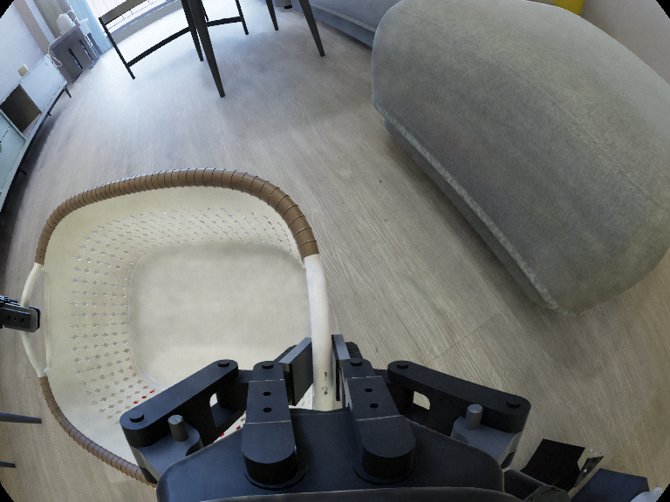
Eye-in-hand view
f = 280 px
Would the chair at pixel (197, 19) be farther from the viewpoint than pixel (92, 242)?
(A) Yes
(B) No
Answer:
A
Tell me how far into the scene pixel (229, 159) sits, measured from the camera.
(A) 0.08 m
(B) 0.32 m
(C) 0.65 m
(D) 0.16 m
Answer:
C
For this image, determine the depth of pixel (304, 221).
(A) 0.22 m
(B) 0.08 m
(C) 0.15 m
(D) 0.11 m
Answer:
C
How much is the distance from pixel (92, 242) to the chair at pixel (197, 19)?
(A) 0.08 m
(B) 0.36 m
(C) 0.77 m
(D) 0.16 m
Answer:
C
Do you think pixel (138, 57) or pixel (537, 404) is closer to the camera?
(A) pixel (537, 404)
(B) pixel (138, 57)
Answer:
A
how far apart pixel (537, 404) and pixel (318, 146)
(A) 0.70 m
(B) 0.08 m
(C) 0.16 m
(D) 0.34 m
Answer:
A
